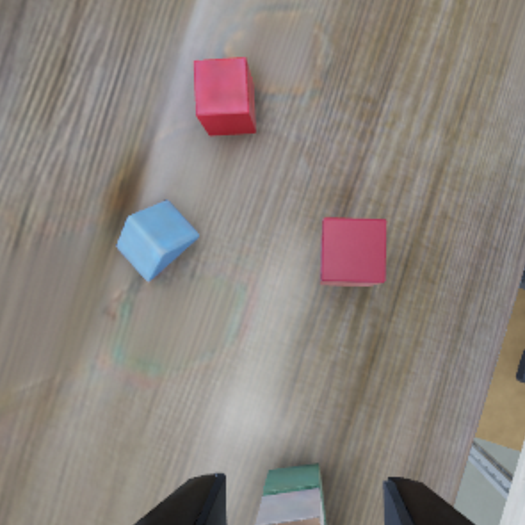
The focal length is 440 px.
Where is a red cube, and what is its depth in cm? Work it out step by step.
Location: (225, 102)
Edges: (195, 98), (254, 94)
Span in the image = sqrt((254 - 195)^2 + (98 - 94)^2) = 59 px
Physical span ≈ 3.1 cm
Distance from the camera = focal length * physical span / span in the image = 440 * 3.1 / 59 = 23.1 cm
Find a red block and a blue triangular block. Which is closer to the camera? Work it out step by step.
Red block: pixel (355, 262), depth ≈ 19.9 cm
Blue triangular block: pixel (161, 228), depth ≈ 24.9 cm
Comparison: 19.9 < 24.9
Answer: red block
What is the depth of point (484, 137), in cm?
26.1
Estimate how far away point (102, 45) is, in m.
0.27
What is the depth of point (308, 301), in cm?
26.0
